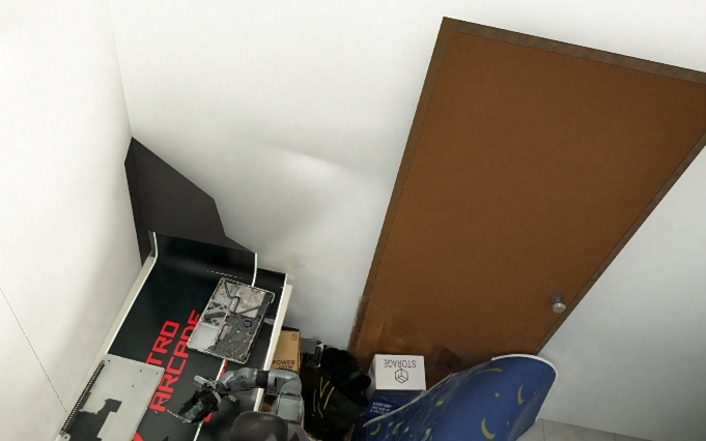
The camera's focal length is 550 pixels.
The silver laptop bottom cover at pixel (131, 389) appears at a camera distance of 1.85 m.
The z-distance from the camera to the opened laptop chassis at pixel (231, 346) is 2.00 m.
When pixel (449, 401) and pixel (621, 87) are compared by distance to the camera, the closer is pixel (621, 87).
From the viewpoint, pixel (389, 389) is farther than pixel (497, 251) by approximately 0.47 m.
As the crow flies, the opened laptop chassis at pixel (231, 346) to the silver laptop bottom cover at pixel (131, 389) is 0.36 m.
